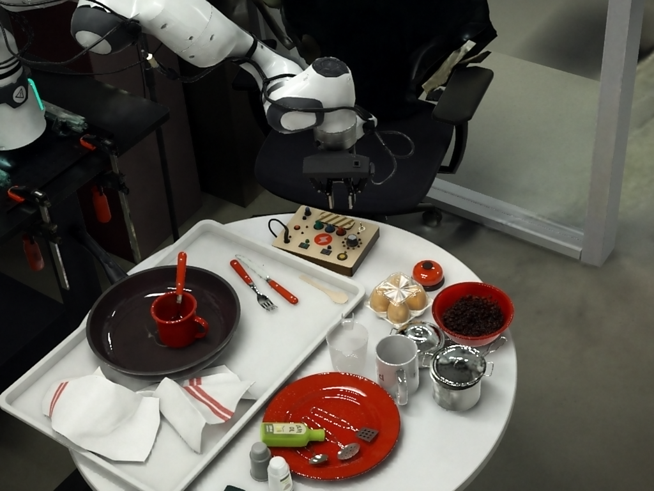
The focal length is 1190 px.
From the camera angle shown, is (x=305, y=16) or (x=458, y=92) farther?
(x=305, y=16)

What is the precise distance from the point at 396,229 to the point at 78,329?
0.728 metres

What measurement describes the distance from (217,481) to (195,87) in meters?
1.768

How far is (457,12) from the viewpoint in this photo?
3168mm

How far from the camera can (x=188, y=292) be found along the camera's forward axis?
2.517 m

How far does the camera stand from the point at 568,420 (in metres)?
3.144

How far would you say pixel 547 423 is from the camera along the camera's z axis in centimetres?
314.1

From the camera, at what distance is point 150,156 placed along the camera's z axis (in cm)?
357.4

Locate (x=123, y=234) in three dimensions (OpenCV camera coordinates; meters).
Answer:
(-0.623, -0.032, 3.644)

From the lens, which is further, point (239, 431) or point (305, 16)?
point (305, 16)

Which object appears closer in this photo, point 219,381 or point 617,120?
point 219,381

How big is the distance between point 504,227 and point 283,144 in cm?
79.7

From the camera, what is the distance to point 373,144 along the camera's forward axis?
3.313 meters

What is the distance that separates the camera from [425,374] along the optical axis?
2.320 meters

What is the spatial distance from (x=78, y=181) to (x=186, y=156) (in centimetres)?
129.4

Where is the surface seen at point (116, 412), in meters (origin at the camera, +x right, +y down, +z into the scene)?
(-0.393, 0.312, 2.218)

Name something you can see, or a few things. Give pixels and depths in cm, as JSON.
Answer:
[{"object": "red handled utensil", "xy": [180, 289], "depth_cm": 239.8}, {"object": "green bottle", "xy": [285, 433], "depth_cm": 217.1}, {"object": "white towel", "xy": [121, 415], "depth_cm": 222.5}]

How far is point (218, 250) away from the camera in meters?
2.626
